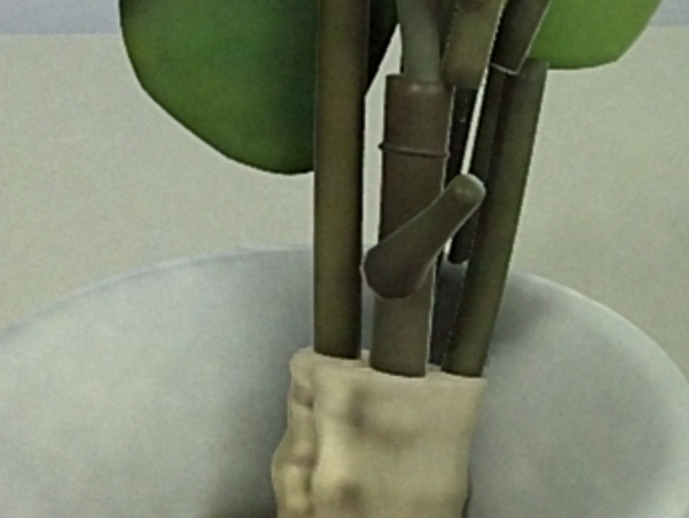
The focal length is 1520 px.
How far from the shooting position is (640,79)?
56.0 cm

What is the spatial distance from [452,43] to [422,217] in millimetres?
12

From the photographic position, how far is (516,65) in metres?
0.10

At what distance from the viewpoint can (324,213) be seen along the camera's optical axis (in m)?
0.10

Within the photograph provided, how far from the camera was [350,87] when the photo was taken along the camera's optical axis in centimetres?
10.0

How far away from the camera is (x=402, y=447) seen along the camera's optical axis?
102 mm

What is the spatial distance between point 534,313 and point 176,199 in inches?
14.75

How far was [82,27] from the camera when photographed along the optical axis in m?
0.64

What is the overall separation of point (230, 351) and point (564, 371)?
0.078 feet

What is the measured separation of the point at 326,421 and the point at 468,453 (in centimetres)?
1.1

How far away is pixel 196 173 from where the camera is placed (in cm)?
49.2

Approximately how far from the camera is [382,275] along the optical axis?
98mm

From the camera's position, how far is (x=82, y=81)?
58.1cm

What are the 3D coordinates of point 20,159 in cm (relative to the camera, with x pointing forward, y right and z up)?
(50.8, -11.0, 3.4)

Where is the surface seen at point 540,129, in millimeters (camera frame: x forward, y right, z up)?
(518, 65, 44)

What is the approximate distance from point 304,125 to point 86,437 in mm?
26

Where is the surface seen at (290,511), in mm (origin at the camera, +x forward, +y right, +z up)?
(103, -4, -17)
